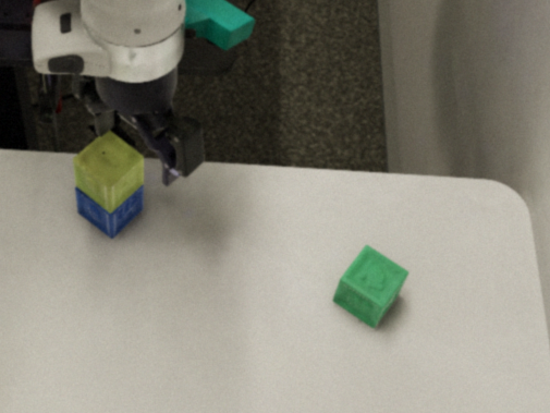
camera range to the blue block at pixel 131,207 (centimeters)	108
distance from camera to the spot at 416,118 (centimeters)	181
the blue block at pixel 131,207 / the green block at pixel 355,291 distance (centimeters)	26
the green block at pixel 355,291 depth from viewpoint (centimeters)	103
